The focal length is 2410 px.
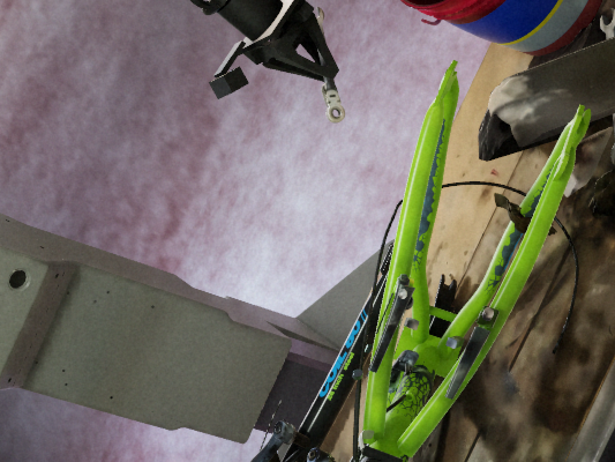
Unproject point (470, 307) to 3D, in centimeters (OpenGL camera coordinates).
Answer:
(18.9, -8.9, -280.2)

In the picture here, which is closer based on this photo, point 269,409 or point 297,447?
point 297,447

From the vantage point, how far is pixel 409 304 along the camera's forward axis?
2572 millimetres

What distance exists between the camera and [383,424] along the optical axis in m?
2.611

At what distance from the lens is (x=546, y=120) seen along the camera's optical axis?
2.752 metres

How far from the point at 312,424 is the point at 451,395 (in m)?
0.454

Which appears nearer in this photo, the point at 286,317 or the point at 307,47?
the point at 307,47

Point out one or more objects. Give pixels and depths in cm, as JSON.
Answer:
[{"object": "grey-brown slab", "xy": [591, 77], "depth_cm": 275.8}]

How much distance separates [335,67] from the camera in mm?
2783

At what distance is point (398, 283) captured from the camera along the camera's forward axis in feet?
8.423

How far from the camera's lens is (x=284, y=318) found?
381.1cm

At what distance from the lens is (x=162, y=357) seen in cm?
327.1

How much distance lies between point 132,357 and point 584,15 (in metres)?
0.806

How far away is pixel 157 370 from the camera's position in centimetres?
327.4

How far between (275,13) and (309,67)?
0.076 m

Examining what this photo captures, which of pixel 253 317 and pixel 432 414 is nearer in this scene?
pixel 432 414

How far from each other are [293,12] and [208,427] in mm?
820

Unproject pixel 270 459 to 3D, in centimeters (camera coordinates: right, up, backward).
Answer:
(-4.6, -28.1, -297.2)
